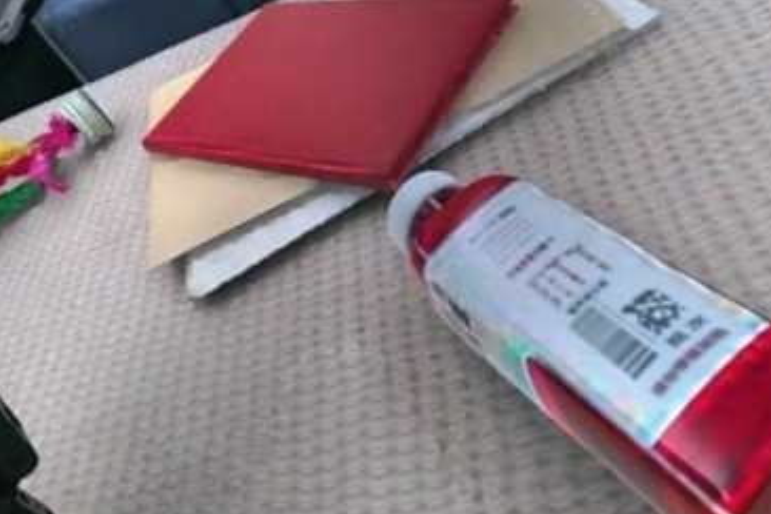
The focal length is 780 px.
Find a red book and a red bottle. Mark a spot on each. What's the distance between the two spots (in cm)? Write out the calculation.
Red book: pixel (323, 60), depth ≈ 50.3 cm
Red bottle: pixel (540, 283), depth ≈ 26.2 cm
Offset in the image plane ≈ 13.7 cm
Depth offset = 50.3 − 26.2 = 24.1 cm
Total distance = √(offset in the image plane² + depth offset²) = √(13.7² + 24.1²) = 27.7 cm
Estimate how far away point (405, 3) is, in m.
0.510
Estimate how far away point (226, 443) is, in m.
0.354
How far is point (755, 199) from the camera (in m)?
0.323
